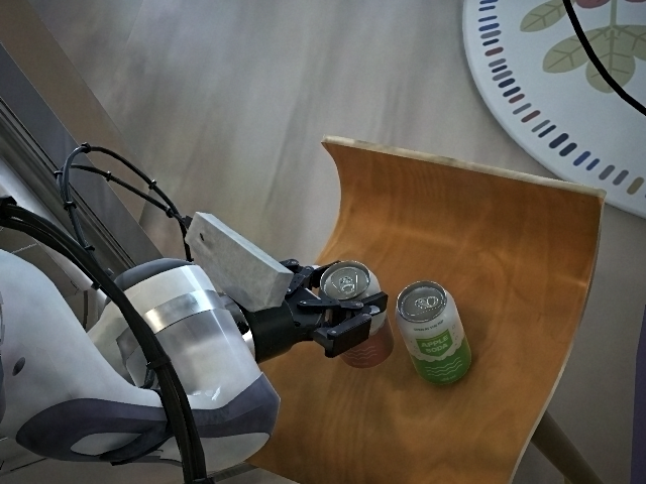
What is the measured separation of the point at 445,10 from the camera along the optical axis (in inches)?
92.59

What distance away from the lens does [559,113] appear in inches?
80.84

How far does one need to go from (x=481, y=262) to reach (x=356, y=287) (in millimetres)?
221

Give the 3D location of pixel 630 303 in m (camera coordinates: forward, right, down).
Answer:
(1.763, 0.548, 0.109)

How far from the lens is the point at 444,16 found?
2.341 m

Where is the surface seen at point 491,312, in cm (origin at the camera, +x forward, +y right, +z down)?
(115.7, 19.7, 8.2)

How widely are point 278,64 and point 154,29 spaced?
43.3 cm

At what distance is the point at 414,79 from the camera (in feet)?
7.385

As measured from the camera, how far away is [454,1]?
236.1cm

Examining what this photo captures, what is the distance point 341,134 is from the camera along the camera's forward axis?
7.279ft

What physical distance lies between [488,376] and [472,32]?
1332 mm

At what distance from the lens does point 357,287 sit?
103.2 centimetres

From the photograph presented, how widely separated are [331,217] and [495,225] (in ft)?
3.064

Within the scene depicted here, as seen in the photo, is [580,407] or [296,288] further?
[580,407]

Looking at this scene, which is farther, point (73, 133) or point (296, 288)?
point (73, 133)

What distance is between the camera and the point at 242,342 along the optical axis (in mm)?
813

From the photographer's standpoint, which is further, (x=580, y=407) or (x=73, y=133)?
(x=73, y=133)

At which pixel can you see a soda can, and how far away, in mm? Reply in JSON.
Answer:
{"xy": [433, 327], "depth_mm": 1034}
